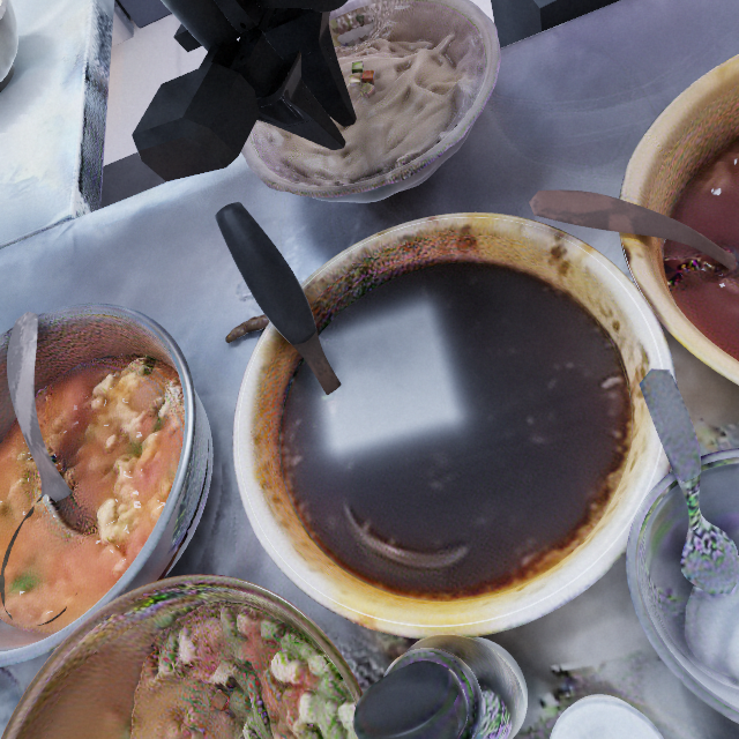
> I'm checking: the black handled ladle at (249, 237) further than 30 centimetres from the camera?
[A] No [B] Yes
B
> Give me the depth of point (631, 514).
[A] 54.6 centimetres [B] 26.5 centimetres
B
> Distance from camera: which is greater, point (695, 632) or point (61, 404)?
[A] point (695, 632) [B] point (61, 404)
B
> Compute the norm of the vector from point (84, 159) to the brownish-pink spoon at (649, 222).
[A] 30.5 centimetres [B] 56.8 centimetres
B
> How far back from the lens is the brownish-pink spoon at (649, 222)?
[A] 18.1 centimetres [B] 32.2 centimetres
B
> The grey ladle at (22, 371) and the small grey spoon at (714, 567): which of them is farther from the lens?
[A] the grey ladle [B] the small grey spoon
A
